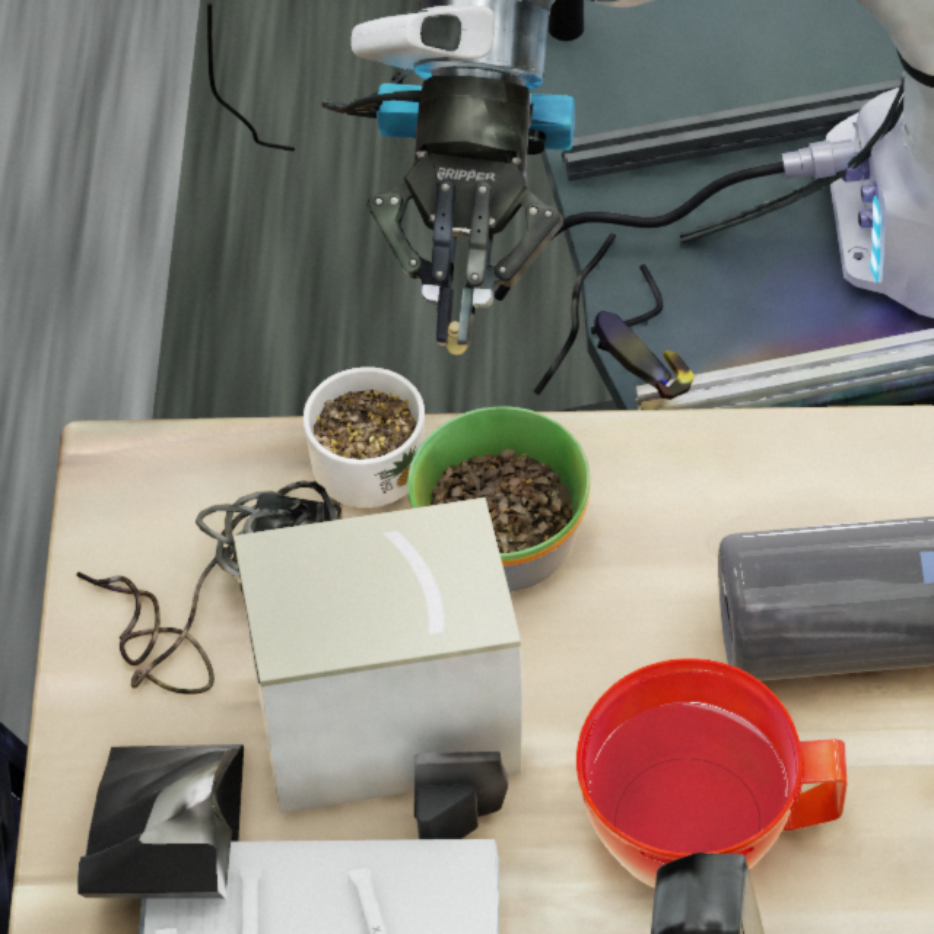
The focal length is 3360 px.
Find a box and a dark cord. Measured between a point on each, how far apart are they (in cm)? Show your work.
Box: pixel (339, 695), depth ≈ 202.1 cm
Dark cord: pixel (152, 664), depth ≈ 218.3 cm
Gap across the image ≈ 12.8 cm
Depth gap = 218.3 - 202.1 = 16.2 cm
Distance = √(gap across the image² + depth gap²) = √(12.8² + 16.2²) = 20.6 cm
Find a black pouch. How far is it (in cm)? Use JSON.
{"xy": [177, 854], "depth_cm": 199.7}
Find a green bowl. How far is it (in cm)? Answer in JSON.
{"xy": [552, 445], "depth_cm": 222.7}
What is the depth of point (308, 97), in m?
3.827
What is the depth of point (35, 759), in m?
2.153
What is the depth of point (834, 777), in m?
2.035
